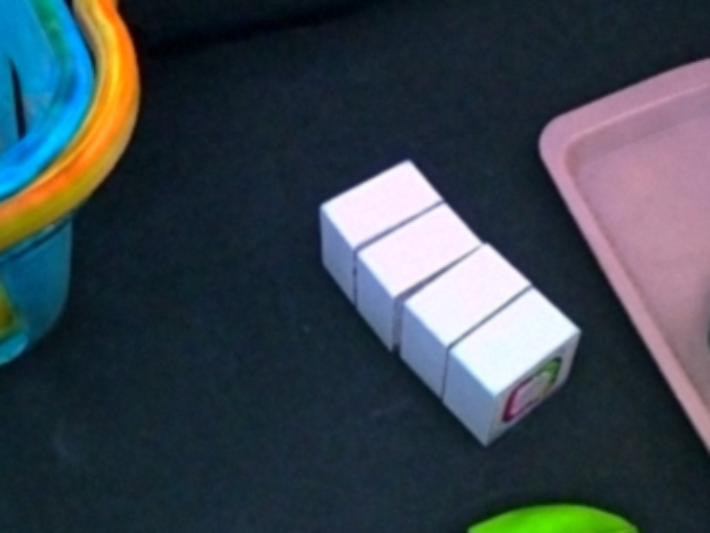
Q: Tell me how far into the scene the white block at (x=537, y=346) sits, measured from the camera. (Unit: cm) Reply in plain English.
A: Somewhere near 37.5 cm.
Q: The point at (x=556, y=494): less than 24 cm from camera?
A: nope
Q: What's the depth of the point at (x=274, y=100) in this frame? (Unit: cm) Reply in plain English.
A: 48.1 cm, roughly.
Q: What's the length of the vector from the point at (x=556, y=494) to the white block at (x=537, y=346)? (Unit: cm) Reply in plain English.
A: Close to 5.1 cm.
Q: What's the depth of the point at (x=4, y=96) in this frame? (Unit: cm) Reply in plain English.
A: 40.5 cm or so.
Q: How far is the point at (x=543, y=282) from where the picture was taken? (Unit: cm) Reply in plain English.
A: Depth: 43.3 cm.
